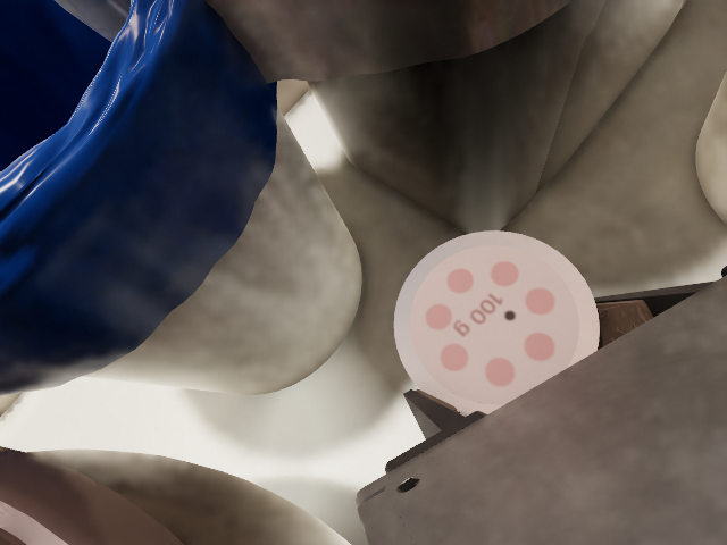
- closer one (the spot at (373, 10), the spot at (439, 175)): the spot at (373, 10)
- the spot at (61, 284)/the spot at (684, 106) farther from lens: the spot at (684, 106)
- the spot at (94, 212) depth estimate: 111 mm
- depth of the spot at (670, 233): 287 mm
